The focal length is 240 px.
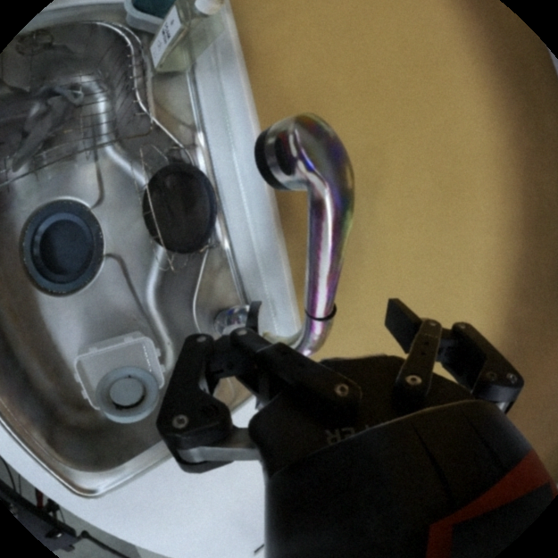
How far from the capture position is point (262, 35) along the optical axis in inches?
9.97

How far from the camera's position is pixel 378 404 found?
2.75 inches

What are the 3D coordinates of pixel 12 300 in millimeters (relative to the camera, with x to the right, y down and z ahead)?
(-515, 43, 268)

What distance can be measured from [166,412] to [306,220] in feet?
1.112

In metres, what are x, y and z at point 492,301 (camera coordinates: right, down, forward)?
(0.250, 0.027, 0.210)

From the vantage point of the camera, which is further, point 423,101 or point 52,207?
point 52,207

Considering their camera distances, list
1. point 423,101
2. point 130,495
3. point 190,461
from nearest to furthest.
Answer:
point 190,461
point 423,101
point 130,495

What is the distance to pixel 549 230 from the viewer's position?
135mm

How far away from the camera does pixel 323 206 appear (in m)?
0.148

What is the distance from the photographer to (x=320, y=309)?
0.665ft

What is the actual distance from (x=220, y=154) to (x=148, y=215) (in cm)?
17.5

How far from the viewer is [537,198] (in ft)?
0.443

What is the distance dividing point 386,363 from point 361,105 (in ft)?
0.935

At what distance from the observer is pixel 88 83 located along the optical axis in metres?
0.291

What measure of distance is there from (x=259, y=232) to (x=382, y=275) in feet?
0.743

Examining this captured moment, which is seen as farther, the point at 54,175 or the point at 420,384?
the point at 54,175

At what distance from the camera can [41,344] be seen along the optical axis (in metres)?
0.318
